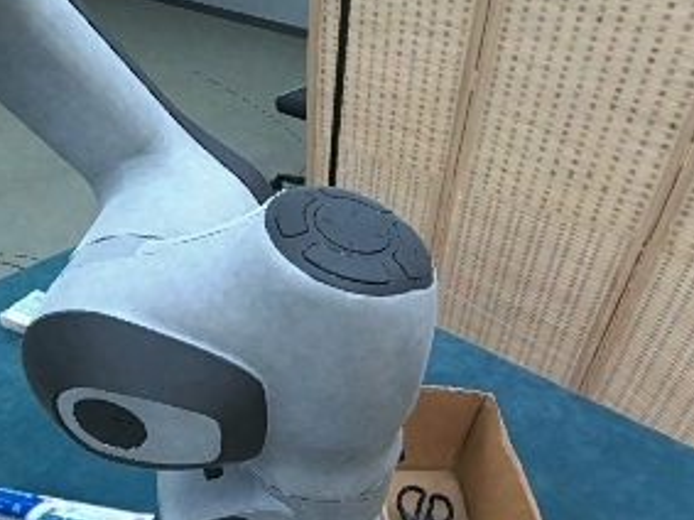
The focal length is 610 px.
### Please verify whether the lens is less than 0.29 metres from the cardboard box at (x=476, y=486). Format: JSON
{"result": false}

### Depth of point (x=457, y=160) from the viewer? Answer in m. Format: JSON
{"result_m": 1.6}

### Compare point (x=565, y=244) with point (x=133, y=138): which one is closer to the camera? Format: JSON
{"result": "point (x=133, y=138)"}

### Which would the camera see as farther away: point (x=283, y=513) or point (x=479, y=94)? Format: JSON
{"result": "point (x=479, y=94)"}

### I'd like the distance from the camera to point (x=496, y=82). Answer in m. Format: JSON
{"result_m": 1.5}

